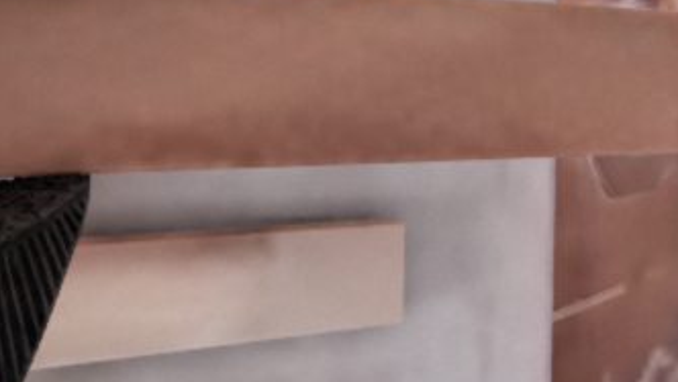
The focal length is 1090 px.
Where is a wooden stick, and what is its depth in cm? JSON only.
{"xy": [337, 274], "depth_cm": 28.1}
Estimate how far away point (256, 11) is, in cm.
21.1
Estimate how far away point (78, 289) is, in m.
0.244
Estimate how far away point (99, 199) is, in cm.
25.7
